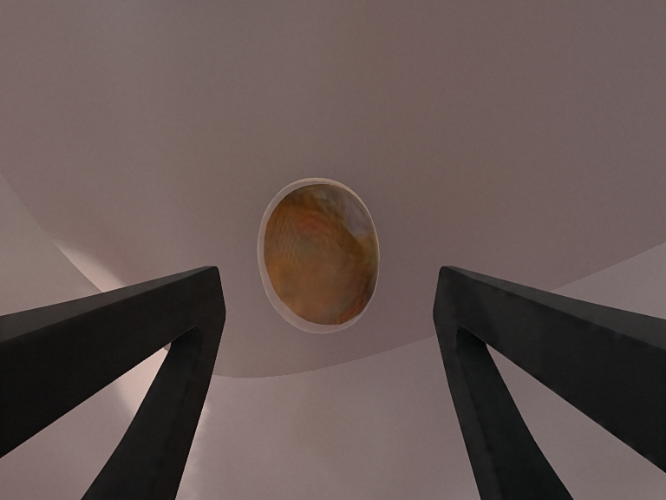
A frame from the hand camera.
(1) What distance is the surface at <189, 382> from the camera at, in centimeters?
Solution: approx. 6.1 cm
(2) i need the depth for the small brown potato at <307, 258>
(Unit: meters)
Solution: approx. 0.080 m
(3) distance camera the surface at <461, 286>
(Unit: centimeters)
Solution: approx. 6.3 cm
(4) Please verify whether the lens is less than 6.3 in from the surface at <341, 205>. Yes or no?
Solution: yes
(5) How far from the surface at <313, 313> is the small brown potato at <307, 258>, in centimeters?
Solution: approx. 1.7 cm
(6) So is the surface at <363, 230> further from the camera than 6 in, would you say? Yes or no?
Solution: no
